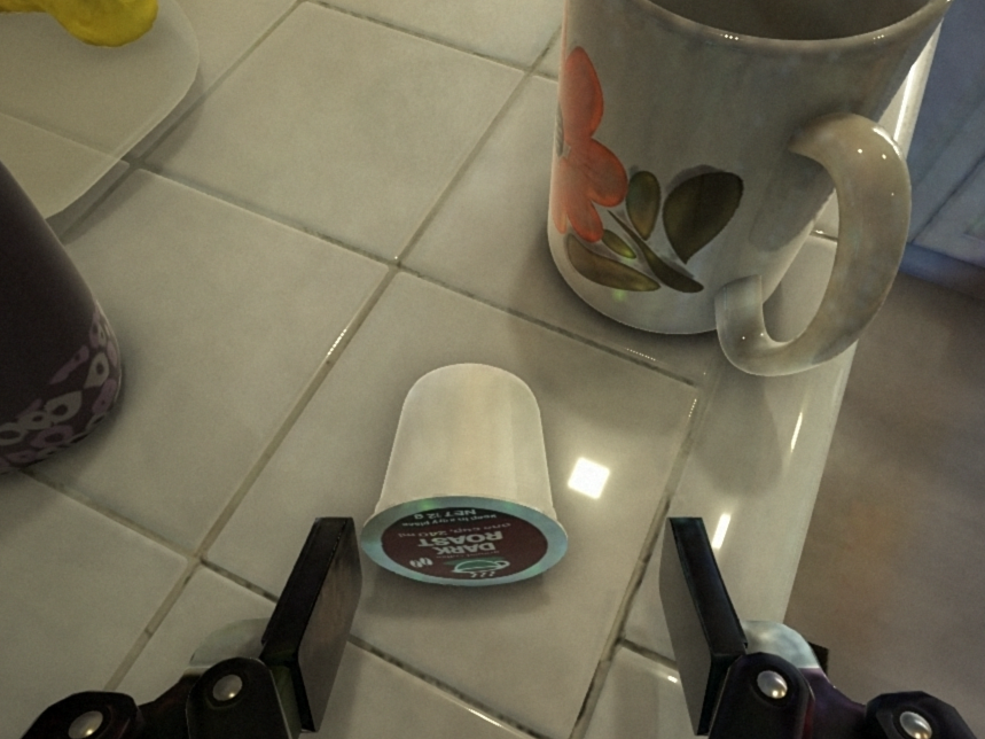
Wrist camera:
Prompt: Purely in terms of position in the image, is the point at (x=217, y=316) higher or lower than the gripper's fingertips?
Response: In the image, the point at (x=217, y=316) appears higher than the gripper's fingertips.

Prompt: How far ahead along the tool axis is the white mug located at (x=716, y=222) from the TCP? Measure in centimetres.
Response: 4.7 cm or so.

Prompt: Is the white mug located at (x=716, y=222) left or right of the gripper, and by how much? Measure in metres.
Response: Just about 0.052 m to the right.

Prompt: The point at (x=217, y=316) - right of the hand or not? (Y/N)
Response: N

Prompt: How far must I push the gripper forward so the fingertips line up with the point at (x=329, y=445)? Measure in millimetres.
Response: Looks like 46 mm.

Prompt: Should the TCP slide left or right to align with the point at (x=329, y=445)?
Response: Pretty sure it's left.

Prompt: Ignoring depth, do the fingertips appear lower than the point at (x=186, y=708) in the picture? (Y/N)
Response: N.

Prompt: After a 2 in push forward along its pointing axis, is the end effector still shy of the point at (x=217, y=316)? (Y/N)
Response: Y

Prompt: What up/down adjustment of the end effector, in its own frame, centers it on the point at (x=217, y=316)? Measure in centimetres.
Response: It's 2.0 cm up.

